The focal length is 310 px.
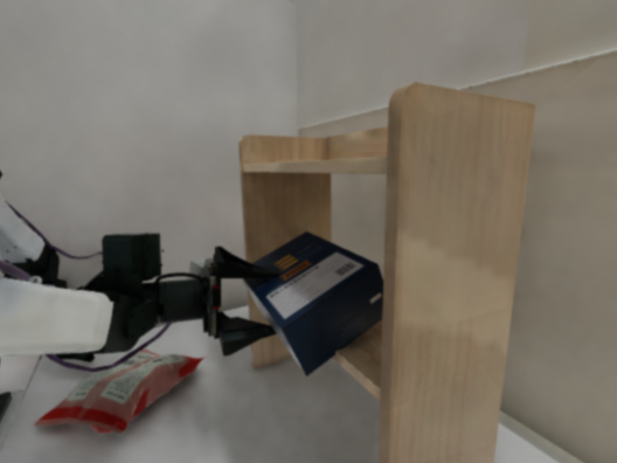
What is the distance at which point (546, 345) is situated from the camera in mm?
471

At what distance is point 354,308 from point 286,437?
28.1 cm

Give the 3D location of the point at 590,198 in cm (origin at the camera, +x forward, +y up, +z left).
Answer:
(40.6, 4.4, -36.8)

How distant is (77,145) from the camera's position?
721 millimetres

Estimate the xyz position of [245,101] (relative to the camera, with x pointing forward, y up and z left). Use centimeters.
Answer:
(91.3, 38.9, 18.7)

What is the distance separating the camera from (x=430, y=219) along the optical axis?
0.27 meters

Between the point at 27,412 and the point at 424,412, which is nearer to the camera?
the point at 424,412

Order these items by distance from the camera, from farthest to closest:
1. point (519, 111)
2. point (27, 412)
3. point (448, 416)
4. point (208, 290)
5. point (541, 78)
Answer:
point (27, 412)
point (541, 78)
point (208, 290)
point (448, 416)
point (519, 111)

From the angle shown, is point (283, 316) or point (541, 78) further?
point (541, 78)

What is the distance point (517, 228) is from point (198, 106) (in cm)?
81.0

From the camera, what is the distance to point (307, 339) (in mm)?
342

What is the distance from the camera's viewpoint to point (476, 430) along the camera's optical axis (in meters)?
0.38

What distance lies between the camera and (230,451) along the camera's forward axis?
0.47 meters

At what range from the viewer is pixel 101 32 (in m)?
0.71

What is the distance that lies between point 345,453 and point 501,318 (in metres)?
0.30

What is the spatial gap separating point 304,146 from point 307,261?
288 millimetres

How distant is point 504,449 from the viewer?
0.47m
